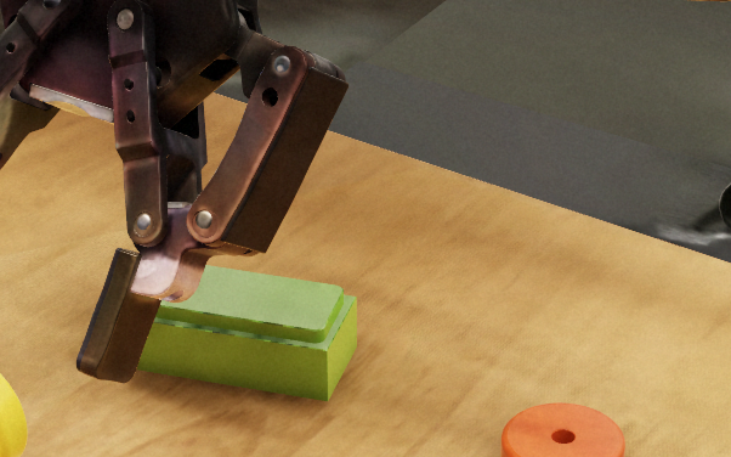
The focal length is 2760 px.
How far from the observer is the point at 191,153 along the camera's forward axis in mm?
774

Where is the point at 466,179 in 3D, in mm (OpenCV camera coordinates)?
(36, -17, 969)

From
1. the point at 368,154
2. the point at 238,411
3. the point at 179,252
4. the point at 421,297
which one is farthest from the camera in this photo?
the point at 368,154

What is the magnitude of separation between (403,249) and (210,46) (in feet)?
0.620

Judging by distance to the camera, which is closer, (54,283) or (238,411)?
(238,411)

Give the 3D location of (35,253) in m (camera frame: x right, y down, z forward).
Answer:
(-0.111, 0.008, 0.927)

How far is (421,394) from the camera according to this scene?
0.858 metres

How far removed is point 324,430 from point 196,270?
0.326 ft

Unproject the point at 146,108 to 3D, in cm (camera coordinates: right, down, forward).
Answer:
(-6.0, -3.3, 75.6)

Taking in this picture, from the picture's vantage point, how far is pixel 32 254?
0.927 meters

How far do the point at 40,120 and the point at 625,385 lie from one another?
20.2cm

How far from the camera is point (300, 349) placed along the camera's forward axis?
847 millimetres

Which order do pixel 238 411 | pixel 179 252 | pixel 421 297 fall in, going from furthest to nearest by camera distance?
1. pixel 421 297
2. pixel 238 411
3. pixel 179 252

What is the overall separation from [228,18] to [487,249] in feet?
0.656

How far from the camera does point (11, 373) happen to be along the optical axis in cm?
86.8

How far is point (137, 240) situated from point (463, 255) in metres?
0.196

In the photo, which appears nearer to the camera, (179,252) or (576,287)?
(179,252)

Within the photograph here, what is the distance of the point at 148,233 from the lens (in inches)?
29.70

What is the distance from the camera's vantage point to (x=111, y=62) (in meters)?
0.763

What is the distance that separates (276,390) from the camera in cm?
85.8

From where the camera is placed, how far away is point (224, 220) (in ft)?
2.441

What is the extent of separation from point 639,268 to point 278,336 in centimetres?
13.9

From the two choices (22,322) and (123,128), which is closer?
(123,128)
